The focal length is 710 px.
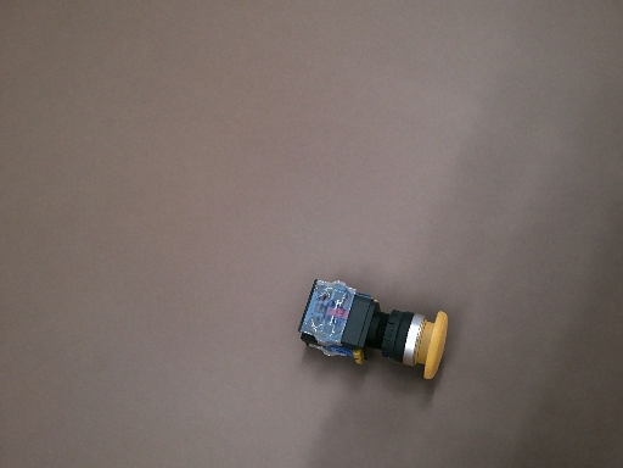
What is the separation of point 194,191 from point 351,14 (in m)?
0.18

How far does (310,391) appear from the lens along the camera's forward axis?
0.41 meters

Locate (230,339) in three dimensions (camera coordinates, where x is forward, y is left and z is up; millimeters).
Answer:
(433, 49, -64)

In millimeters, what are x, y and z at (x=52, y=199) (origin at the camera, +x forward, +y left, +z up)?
(487, 178, 24)

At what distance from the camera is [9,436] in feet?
1.38

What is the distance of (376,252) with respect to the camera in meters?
0.45

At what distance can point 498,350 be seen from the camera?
41.4cm

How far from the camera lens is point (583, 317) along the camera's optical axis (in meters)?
0.42

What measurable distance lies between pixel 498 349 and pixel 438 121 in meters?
0.16

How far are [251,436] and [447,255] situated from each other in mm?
161

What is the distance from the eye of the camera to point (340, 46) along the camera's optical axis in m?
0.52

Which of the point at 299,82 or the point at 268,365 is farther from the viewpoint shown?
the point at 299,82

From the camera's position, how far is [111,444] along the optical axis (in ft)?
1.36

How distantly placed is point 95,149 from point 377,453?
0.28 meters

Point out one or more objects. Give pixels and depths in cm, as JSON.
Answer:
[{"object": "button", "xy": [341, 321], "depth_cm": 39.9}]

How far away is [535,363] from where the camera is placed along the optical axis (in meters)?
0.41

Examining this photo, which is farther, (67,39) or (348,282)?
(67,39)

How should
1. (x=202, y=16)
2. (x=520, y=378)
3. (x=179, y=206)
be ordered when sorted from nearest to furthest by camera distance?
(x=520, y=378), (x=179, y=206), (x=202, y=16)
